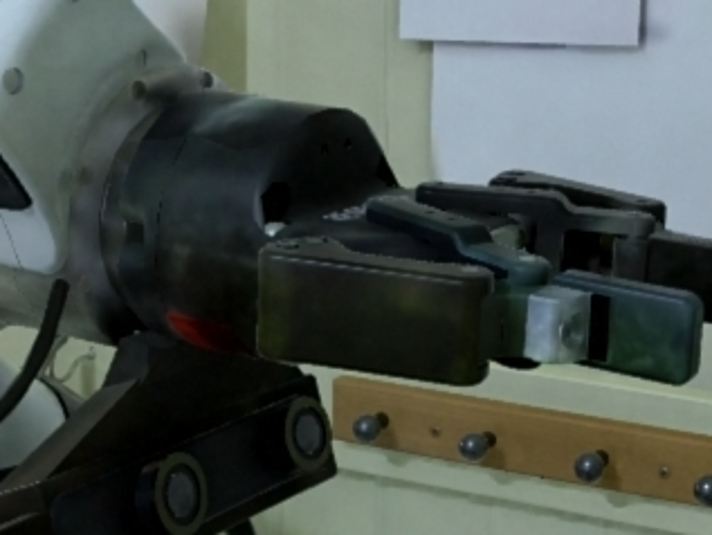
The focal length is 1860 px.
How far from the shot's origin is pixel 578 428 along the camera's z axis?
1.185m

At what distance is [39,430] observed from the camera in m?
0.615

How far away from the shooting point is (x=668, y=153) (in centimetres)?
114.3

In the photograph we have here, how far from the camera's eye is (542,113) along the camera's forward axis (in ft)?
3.867

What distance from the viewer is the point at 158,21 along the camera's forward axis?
1261 mm

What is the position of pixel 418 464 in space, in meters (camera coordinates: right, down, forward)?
(0.043, 0.133, 1.266)

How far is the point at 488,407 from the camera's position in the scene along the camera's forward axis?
3.986ft

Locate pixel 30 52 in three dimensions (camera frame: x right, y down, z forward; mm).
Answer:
(-86, -57, 497)

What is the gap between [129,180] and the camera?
0.522m

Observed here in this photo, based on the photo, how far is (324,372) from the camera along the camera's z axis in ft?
4.229

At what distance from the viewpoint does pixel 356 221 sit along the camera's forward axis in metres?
0.502
